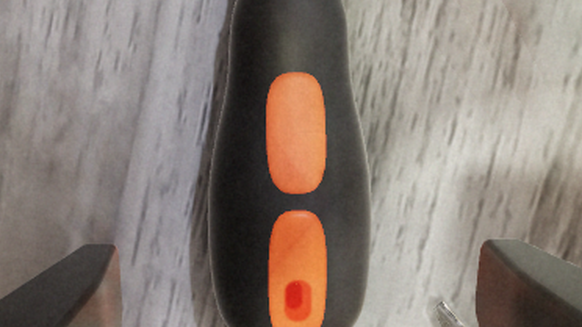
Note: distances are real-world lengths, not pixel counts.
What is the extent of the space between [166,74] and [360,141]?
0.04 meters

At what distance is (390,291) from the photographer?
18.8cm

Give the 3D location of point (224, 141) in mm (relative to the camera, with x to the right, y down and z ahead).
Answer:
(-12, -4, 159)

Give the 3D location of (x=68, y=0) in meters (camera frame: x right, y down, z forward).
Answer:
(-0.044, -0.032, 0.170)

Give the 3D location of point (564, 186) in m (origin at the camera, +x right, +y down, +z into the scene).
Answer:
(0.056, 0.005, 0.185)

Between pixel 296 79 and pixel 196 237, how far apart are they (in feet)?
0.15

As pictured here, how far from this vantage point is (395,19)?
0.573ft

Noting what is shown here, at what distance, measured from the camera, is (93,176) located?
0.585 ft

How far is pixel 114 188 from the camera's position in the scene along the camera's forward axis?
0.588ft

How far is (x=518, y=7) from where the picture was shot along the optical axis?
0.18 m

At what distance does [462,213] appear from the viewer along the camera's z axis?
0.607 ft

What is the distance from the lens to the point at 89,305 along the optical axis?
0.09m

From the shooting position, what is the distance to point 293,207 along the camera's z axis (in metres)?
0.15

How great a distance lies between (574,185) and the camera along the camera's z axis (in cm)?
18.5

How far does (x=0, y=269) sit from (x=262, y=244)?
6.3 cm
